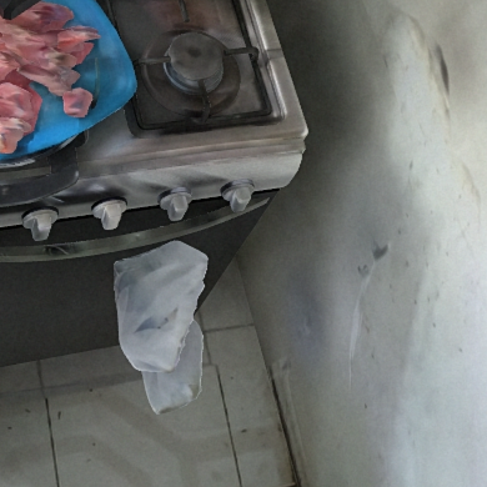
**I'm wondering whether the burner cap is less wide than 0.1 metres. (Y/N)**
Y.

